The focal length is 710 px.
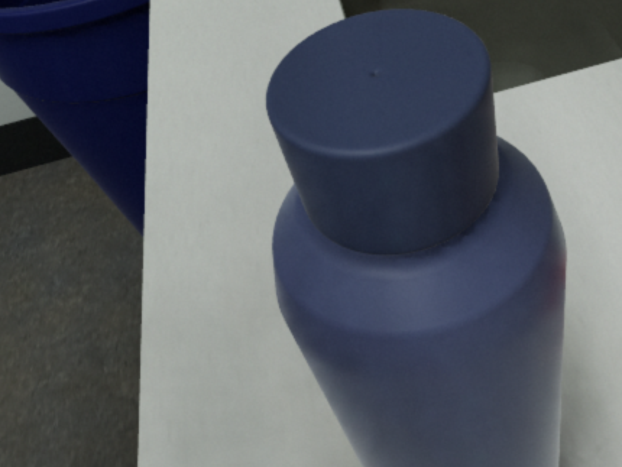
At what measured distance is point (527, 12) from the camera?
72.0cm

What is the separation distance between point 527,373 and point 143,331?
25.3 cm

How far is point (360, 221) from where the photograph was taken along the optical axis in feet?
0.45

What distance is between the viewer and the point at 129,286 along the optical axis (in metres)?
1.63

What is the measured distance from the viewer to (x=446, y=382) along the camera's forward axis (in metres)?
0.15

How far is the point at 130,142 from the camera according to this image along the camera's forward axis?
1234mm

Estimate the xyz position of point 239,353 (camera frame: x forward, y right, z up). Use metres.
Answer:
(0.350, -0.033, -0.059)

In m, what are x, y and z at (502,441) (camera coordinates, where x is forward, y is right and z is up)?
(0.180, 0.051, -0.056)

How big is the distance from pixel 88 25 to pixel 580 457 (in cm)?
96.2

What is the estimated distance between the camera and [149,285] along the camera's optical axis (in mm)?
395

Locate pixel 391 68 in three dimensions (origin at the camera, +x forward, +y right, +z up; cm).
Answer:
(13.4, 1.6, 3.1)

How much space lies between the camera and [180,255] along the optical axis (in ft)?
1.33

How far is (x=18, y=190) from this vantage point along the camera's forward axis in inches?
77.04

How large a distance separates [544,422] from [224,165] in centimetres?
29.4

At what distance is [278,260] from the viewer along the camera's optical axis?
16.4 centimetres
